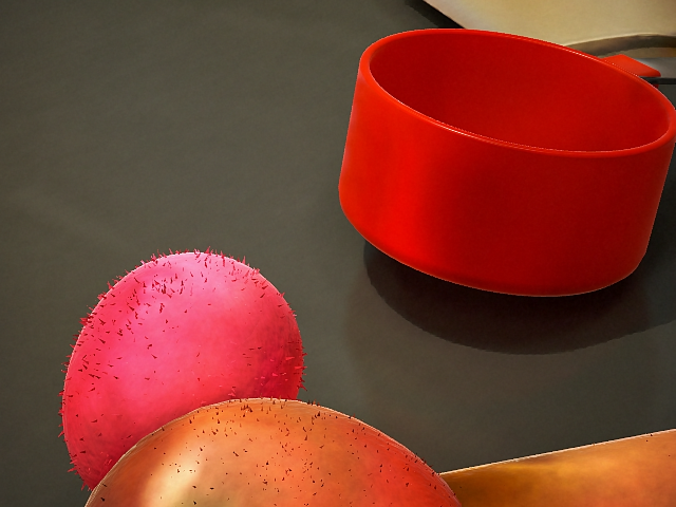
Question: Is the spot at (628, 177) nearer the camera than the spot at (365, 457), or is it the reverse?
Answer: spot at (365, 457)

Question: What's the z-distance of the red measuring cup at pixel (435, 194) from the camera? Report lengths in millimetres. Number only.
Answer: 420

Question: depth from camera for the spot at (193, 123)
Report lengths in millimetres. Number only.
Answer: 515

